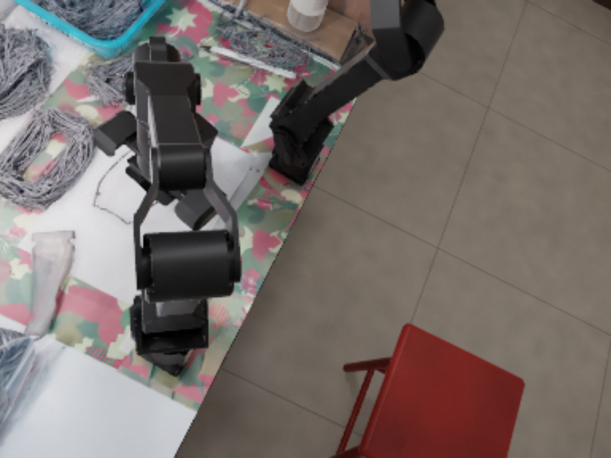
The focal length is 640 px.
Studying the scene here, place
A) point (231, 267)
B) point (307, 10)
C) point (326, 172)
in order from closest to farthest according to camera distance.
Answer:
1. point (231, 267)
2. point (307, 10)
3. point (326, 172)

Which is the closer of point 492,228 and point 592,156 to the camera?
point 492,228

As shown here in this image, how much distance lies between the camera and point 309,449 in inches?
61.90

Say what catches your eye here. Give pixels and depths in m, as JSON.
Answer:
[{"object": "blue plastic basket", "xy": [77, 34], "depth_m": 0.964}, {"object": "translucent grey strip", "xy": [59, 264], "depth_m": 0.877}, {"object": "tangled grey strands", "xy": [258, 42], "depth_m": 1.114}]

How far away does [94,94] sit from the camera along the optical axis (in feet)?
3.275

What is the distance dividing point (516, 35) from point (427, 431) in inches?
66.91

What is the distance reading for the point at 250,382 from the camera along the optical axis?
5.282 feet

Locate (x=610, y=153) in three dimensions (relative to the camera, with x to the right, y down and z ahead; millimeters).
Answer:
(1080, -268, 2215)

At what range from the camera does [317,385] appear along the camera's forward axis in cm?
164.3

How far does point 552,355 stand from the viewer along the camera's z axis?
1827 millimetres

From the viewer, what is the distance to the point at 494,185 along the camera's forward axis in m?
2.040

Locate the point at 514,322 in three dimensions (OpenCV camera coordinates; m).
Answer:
(0.614, 0.273, 1.846)

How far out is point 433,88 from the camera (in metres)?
2.156

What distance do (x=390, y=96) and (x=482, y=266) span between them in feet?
2.093

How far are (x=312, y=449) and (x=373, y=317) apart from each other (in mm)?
388

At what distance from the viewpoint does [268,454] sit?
1547 mm

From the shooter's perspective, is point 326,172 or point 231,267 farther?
point 326,172

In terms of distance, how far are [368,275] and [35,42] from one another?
1088mm
